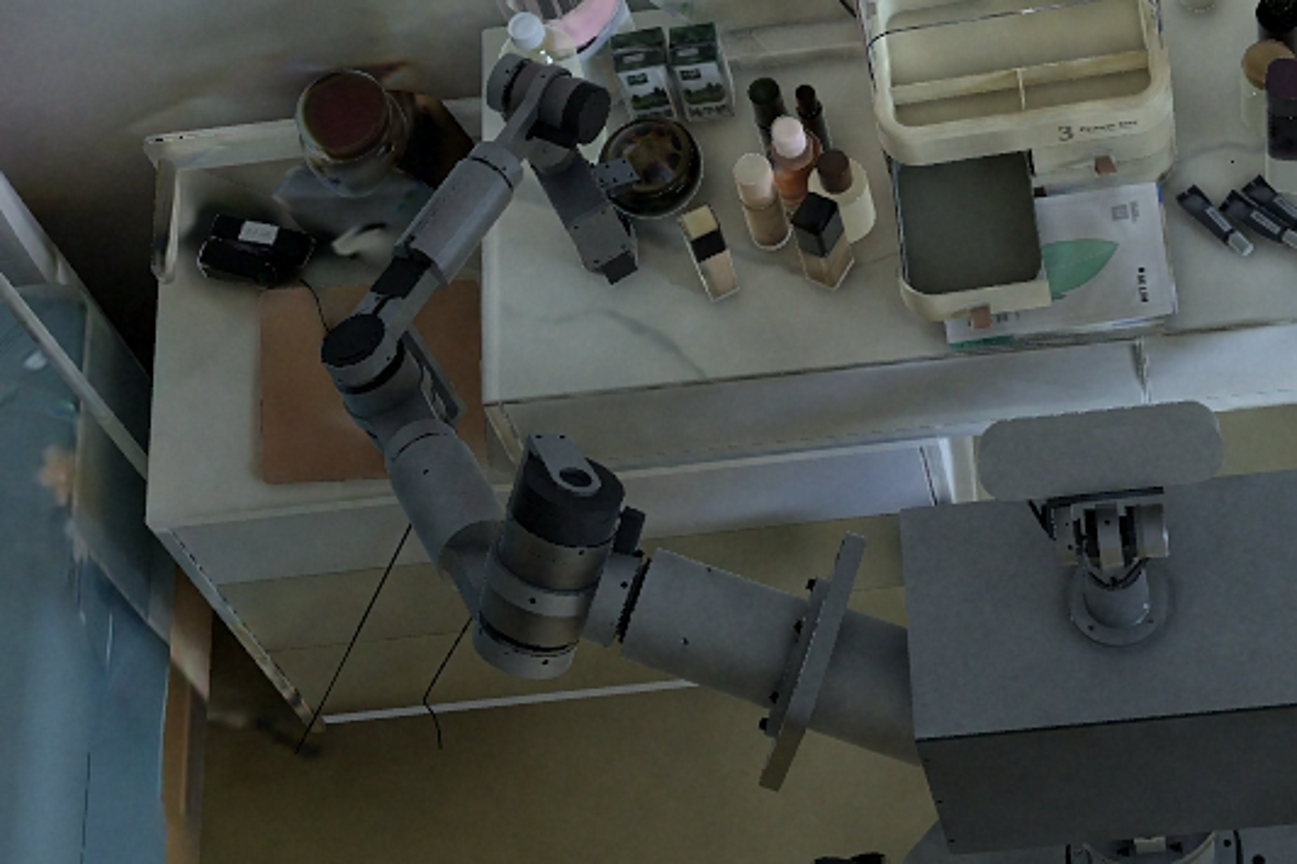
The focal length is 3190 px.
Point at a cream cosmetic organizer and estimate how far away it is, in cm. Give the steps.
Location: (979, 62)
Opposite edges: (876, 125), (1170, 79)
Size in pixels = √((1170 − 876)² + (125 − 79)²) = 298 px
Real size ≈ 25.9 cm
Distance from the camera = focal length × real size ÷ size in pixels = 3190 × 25.9 ÷ 298 = 277.3 cm
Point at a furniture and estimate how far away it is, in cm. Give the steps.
Location: (711, 410)
Opposite edges: (518, 433), (1141, 370)
Size in pixels = √((1141 − 518)² + (433 − 370)²) = 626 px
Real size ≈ 57.2 cm
Distance from the camera = focal length × real size ÷ size in pixels = 3190 × 57.2 ÷ 626 = 291.5 cm
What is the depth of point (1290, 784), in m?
2.22
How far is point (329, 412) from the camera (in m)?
3.06
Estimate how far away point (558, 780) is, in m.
3.48
